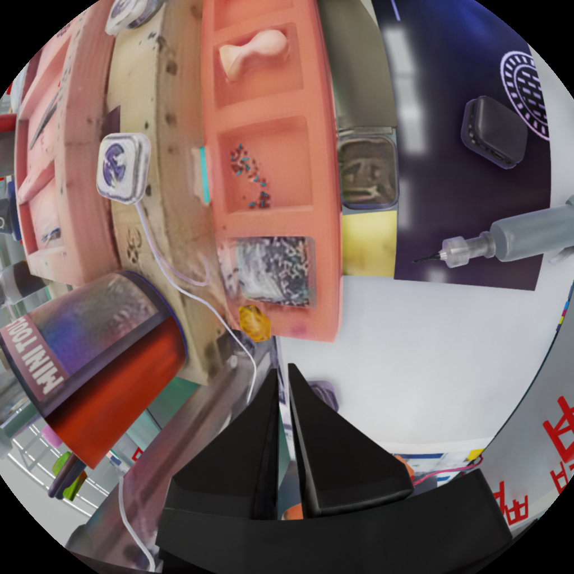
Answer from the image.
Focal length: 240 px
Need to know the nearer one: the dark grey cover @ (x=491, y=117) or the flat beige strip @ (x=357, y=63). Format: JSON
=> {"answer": "dark grey cover"}
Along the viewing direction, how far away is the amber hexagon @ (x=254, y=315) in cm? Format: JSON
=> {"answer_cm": 16.9}
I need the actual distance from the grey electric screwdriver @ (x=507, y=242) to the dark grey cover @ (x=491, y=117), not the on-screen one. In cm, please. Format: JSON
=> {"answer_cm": 7.7}
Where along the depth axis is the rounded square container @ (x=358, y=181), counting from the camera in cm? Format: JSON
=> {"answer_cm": 13.7}
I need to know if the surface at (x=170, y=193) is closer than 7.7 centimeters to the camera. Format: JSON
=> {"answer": false}
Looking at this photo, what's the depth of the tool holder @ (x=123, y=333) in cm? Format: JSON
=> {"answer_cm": 10.7}
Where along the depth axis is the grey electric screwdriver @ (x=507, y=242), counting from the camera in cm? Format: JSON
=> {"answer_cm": 9.5}
